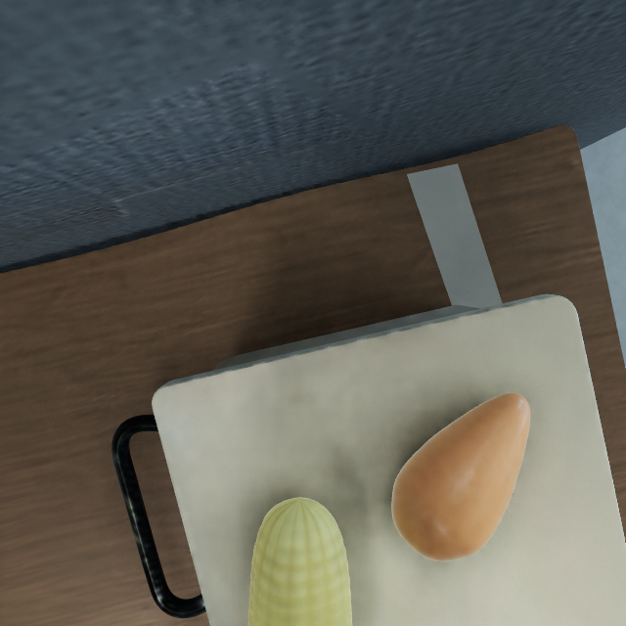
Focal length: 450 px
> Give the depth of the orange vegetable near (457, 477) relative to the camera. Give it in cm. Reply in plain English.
Roughly 12.7 centimeters from the viewpoint.
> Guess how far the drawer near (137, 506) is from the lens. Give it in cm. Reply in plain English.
That's 22.0 centimeters.
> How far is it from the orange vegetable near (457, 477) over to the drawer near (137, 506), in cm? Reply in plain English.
Around 16.4 centimeters, point to point.
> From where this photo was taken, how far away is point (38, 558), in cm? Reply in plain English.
Maybe 26.4 centimeters.
